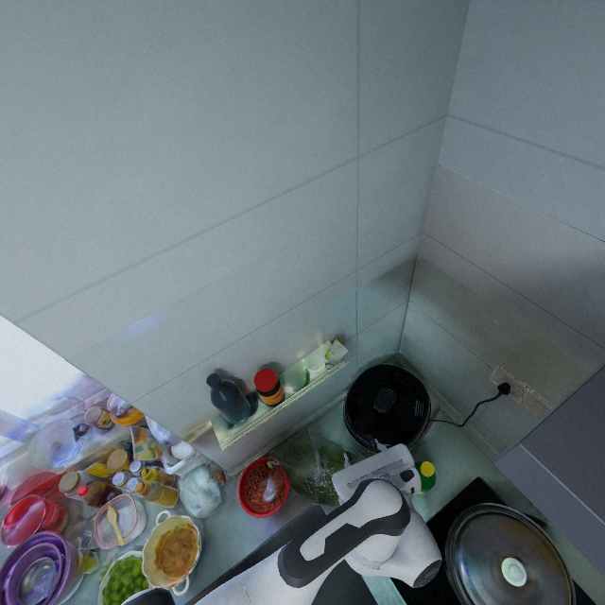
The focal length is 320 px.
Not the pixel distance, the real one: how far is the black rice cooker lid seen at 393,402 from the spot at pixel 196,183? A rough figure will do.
88 cm.

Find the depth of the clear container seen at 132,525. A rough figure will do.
109 cm.

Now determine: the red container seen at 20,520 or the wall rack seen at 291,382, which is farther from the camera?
The red container.

